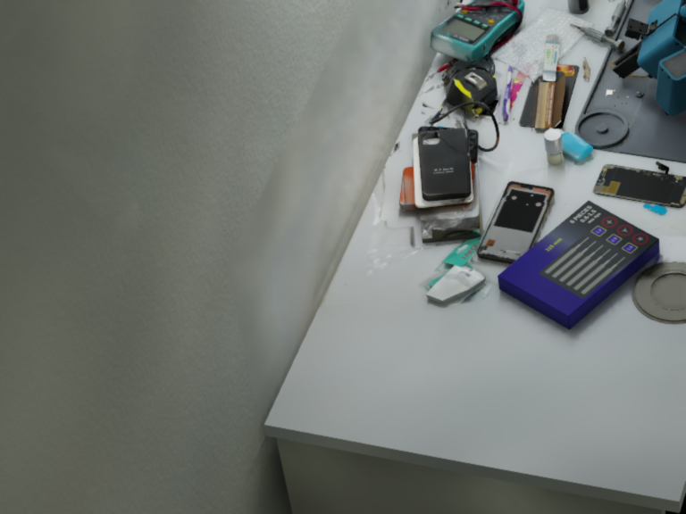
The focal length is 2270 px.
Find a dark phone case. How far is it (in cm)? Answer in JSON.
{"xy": [435, 165], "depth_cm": 355.6}
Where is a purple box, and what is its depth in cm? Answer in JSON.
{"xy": [553, 279], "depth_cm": 336.5}
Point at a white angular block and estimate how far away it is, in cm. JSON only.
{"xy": [448, 291], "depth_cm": 339.9}
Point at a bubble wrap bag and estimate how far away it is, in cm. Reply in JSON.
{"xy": [525, 45], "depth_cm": 377.0}
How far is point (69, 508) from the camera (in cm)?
268.0
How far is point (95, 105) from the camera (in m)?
2.587
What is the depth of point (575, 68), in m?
3.738
